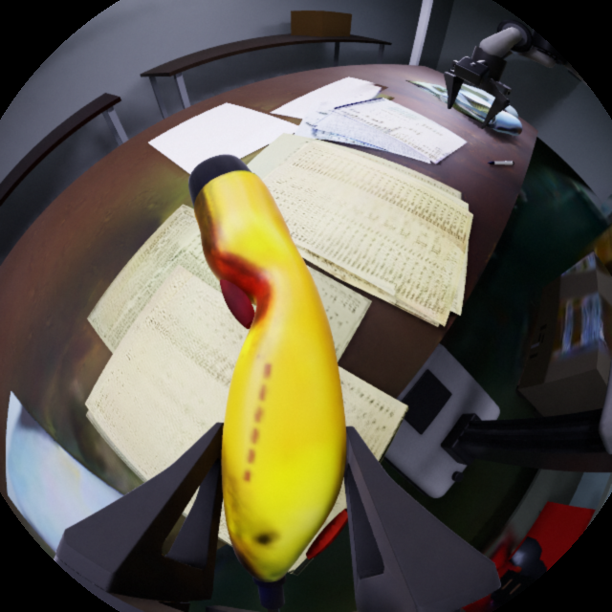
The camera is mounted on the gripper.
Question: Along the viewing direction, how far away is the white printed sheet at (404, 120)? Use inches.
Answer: roughly 15.7 inches

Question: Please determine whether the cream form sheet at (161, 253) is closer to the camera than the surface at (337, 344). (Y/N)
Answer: N

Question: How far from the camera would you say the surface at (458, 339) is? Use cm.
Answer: roughly 107.1 centimetres

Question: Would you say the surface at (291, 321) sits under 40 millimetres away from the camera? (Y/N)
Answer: N

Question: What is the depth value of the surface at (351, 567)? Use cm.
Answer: roughly 64.3 centimetres

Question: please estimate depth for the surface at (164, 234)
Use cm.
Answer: roughly 26.6 centimetres

